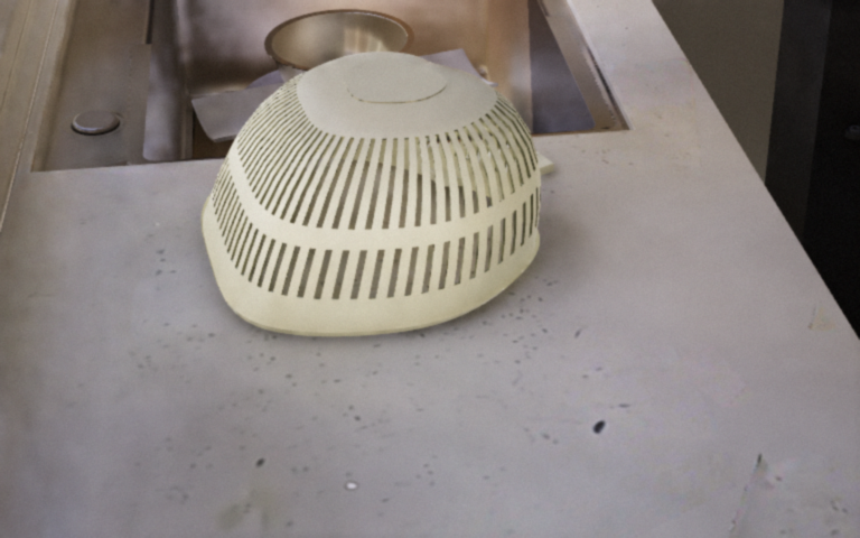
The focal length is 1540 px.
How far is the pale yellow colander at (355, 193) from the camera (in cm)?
100.8
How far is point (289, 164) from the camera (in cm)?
94.8
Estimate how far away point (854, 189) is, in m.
1.581
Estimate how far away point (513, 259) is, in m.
0.975
